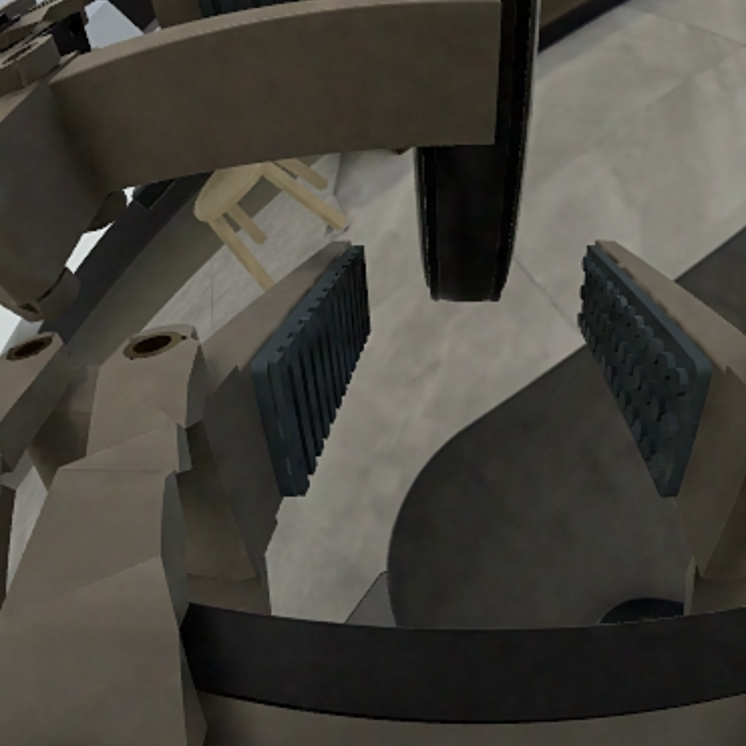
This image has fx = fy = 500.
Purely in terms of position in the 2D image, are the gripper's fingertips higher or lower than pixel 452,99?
Lower.
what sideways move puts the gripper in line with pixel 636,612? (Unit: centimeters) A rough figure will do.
Right 7 cm.
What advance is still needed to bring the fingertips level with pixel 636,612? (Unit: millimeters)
13 mm.
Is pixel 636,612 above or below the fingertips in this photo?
Below.
